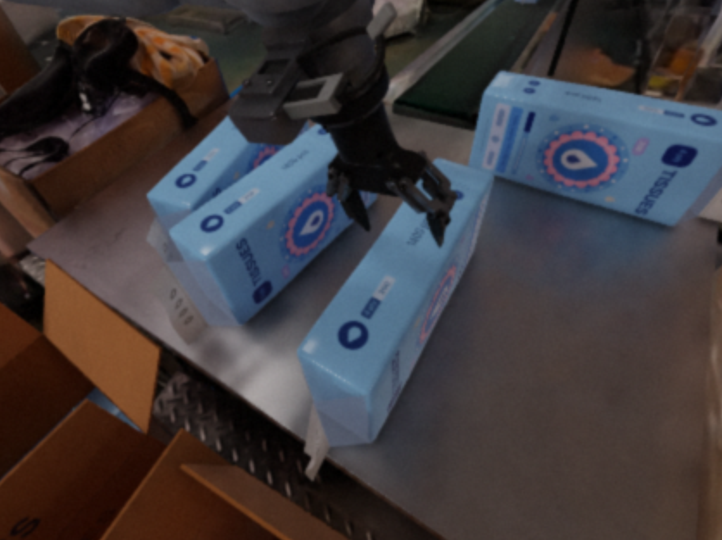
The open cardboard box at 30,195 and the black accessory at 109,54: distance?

34.1 cm

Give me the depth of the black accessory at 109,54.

77.9 cm

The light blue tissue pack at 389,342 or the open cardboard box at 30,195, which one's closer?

the light blue tissue pack

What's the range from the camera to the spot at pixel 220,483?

35.5 cm

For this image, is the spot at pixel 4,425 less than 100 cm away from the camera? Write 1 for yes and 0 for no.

1

